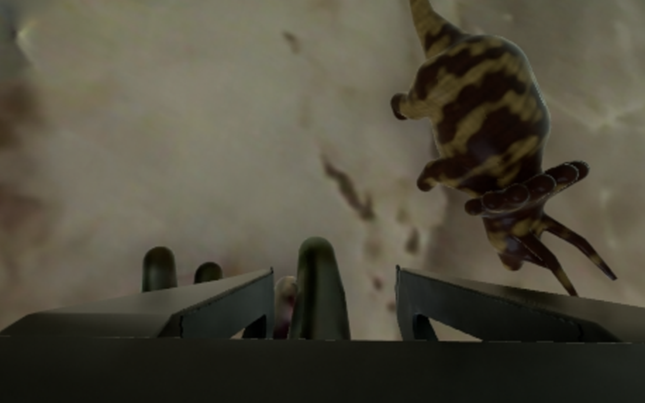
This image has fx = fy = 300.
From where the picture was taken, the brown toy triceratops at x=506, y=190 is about 104 millimetres away.
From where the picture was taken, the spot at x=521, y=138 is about 104 millimetres away.
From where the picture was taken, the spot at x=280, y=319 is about 115 millimetres away.
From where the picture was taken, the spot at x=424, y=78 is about 111 millimetres away.
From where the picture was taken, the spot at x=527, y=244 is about 114 millimetres away.
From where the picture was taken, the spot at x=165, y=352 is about 28 millimetres away.
